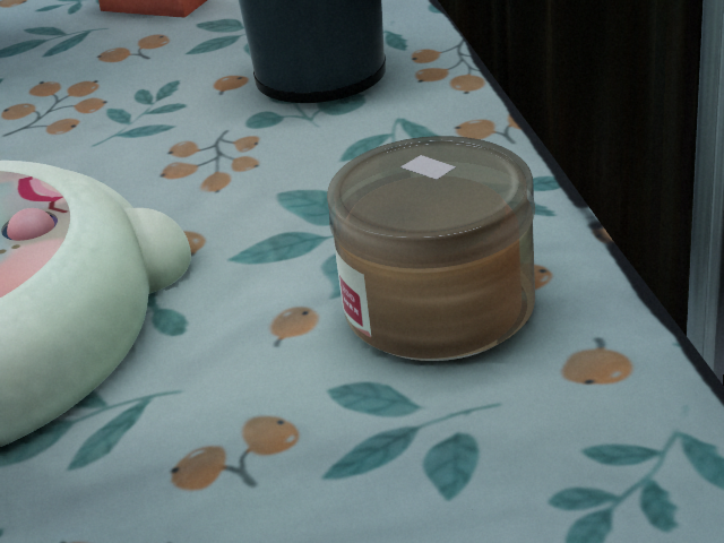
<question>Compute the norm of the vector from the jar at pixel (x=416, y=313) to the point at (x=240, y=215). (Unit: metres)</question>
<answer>0.167 m.</answer>
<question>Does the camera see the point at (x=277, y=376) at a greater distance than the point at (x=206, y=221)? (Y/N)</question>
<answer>N.</answer>
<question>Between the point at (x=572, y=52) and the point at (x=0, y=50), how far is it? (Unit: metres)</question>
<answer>0.596 m.</answer>
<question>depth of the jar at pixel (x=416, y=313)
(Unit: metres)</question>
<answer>0.510 m.</answer>
